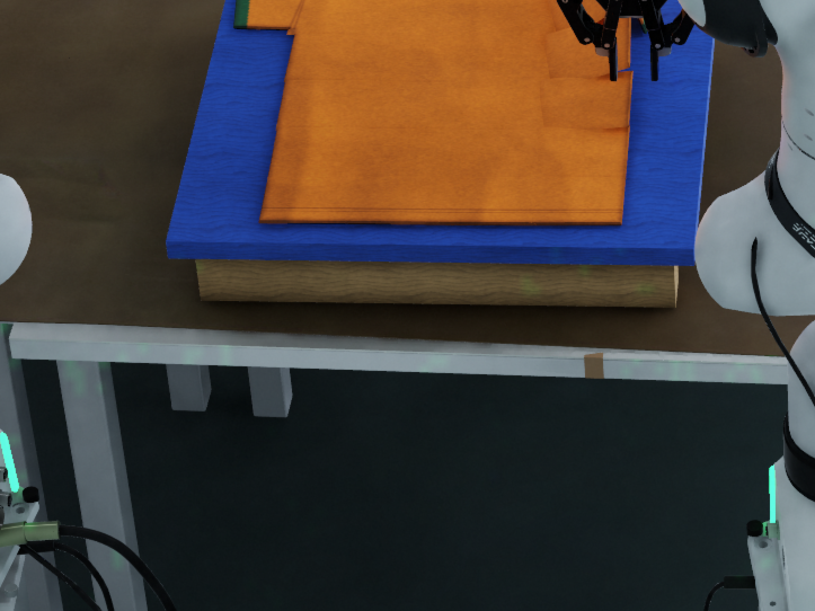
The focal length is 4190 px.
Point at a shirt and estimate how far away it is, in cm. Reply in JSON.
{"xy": [397, 87], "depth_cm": 392.8}
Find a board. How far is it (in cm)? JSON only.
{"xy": [652, 262], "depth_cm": 374.8}
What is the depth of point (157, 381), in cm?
489.7
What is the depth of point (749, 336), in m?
3.773
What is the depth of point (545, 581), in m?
4.615
